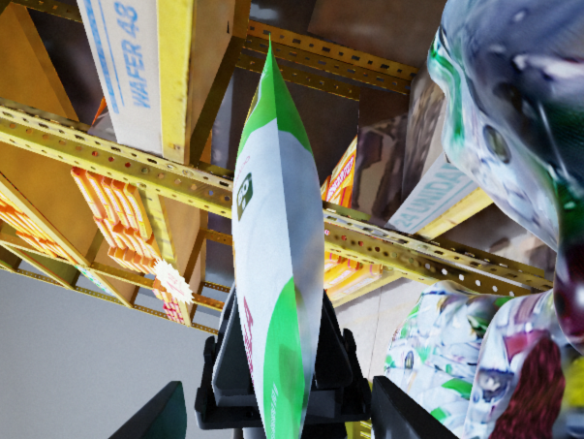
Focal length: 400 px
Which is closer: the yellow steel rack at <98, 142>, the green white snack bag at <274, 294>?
the green white snack bag
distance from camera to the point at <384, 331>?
1027 mm
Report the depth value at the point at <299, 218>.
119 mm
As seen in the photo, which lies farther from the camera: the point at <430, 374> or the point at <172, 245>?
the point at <172, 245>
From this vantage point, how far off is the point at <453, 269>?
578 mm
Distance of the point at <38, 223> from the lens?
981 mm
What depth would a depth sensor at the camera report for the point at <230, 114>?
945 mm
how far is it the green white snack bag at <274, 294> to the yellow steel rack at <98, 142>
512 mm
